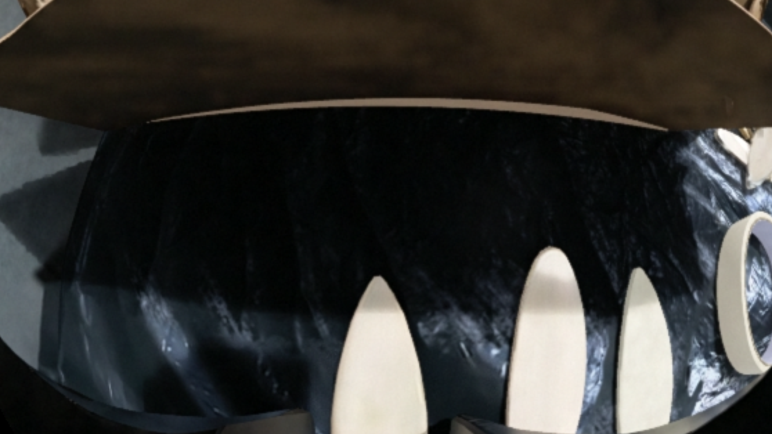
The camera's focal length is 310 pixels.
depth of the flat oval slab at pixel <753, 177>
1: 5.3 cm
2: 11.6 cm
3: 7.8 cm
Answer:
2: 11.6 cm
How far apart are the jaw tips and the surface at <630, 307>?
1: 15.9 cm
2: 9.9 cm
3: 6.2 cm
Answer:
2: 9.9 cm
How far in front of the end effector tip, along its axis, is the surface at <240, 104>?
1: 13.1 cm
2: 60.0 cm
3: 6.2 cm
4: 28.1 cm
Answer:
3: 6.2 cm
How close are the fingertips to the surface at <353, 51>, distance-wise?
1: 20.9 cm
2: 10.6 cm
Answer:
2: 10.6 cm
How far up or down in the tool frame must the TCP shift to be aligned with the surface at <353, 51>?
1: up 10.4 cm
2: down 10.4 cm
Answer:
1: up 10.4 cm
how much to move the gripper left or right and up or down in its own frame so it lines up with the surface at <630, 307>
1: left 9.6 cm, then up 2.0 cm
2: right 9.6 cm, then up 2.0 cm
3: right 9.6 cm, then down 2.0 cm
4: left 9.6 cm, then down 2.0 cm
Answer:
2: right 9.6 cm, then up 2.0 cm
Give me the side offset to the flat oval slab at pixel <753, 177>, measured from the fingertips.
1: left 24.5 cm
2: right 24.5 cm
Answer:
2: right 24.5 cm
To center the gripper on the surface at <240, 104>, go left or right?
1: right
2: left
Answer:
2: left
